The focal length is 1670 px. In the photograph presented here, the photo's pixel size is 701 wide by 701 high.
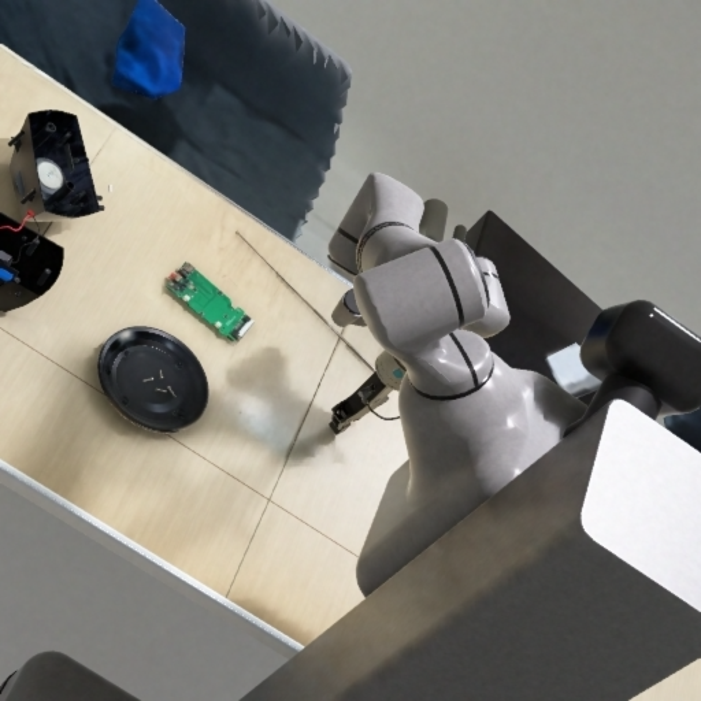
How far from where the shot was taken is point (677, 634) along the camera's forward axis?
1341 mm

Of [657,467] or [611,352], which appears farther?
[611,352]

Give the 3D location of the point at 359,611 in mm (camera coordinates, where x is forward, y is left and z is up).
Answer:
(1663, -9, -260)

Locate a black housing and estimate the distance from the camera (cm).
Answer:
[60, 169], 212.1 cm

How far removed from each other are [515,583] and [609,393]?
28.4 centimetres

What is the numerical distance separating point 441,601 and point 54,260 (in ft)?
2.494

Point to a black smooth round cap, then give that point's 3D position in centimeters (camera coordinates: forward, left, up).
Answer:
[114,368], at (203.0, 28.8, -2.3)

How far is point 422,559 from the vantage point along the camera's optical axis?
5.199 ft

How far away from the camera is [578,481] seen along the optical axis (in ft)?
4.421

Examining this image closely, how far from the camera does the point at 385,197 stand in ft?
5.642

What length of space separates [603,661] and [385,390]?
0.734 m

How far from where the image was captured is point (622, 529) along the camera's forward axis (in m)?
1.320

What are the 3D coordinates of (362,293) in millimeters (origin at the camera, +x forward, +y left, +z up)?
(1501, -10, 51)

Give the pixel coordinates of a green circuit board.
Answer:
[212,301]

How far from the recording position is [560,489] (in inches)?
54.01

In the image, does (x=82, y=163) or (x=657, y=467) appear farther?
(x=82, y=163)

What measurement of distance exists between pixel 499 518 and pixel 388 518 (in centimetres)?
25.0

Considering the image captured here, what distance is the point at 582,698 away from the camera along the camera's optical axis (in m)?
1.435

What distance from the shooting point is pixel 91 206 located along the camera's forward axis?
208.1 cm

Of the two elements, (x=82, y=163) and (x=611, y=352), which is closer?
(x=611, y=352)
